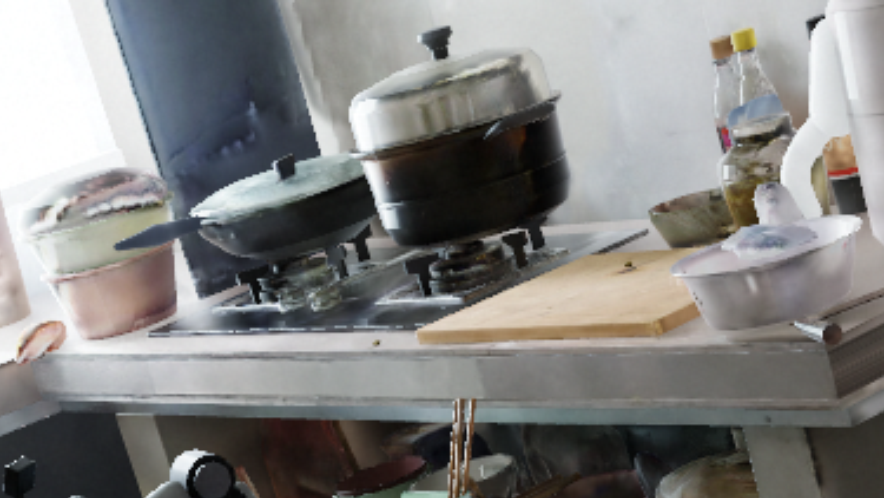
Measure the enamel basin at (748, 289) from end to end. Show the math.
True size: about 19.9 cm
Edge pixels: (686, 290), (855, 256)
Apparent size = sqrt((855 - 686)^2 + (290 - 256)^2) = 172 px
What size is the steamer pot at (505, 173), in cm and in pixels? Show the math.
True size: about 31.0 cm
Edge pixels: (419, 33), (499, 233)
Apparent size = sqrt((499 - 419)^2 + (233 - 33)^2) = 215 px
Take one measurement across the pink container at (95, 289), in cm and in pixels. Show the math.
True size: about 26.1 cm
Edge pixels: (81, 175), (133, 332)
Apparent size = sqrt((133 - 81)^2 + (332 - 175)^2) = 165 px
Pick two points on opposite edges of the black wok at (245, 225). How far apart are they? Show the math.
True size: about 12.7 cm
Edge pixels: (229, 184), (259, 259)
Apparent size = sqrt((259 - 229)^2 + (259 - 184)^2) = 81 px
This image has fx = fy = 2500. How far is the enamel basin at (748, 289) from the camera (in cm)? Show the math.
Distance from the camera = focal length * true size / apparent size = 2500 * 19.9 / 172 = 289.2 cm
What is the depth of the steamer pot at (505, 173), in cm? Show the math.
Distance from the camera = focal length * true size / apparent size = 2500 * 31.0 / 215 = 360.5 cm
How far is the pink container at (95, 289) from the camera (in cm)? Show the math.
Distance from the camera = focal length * true size / apparent size = 2500 * 26.1 / 165 = 395.5 cm
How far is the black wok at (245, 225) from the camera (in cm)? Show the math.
Distance from the camera = focal length * true size / apparent size = 2500 * 12.7 / 81 = 392.0 cm
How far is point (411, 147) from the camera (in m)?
3.425
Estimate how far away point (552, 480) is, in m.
3.649
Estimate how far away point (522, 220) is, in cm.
349.0
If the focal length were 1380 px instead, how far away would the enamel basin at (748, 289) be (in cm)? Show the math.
Distance from the camera = focal length * true size / apparent size = 1380 * 19.9 / 172 = 159.7 cm
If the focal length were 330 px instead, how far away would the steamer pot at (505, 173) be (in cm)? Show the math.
Distance from the camera = focal length * true size / apparent size = 330 * 31.0 / 215 = 47.6 cm
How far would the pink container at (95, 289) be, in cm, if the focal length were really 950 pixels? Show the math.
Distance from the camera = focal length * true size / apparent size = 950 * 26.1 / 165 = 150.3 cm
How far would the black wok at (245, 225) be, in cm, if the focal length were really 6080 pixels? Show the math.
Distance from the camera = focal length * true size / apparent size = 6080 * 12.7 / 81 = 953.3 cm
